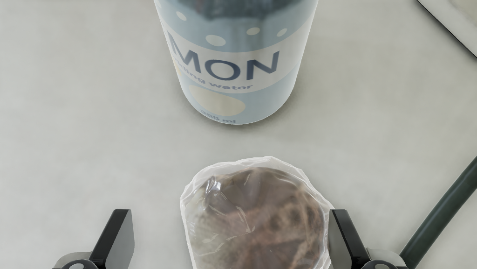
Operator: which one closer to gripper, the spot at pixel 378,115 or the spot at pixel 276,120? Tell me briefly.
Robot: The spot at pixel 276,120 is the closer one.
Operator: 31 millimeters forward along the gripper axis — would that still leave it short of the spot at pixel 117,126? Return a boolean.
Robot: true
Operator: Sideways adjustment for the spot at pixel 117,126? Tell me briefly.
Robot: My estimate is 64 millimeters left.
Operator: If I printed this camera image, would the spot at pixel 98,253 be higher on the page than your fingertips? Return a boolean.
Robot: False.
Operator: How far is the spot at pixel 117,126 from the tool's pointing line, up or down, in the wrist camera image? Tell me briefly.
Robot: 24 millimeters up in the wrist view.
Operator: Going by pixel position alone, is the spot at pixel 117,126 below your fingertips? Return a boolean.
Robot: False.
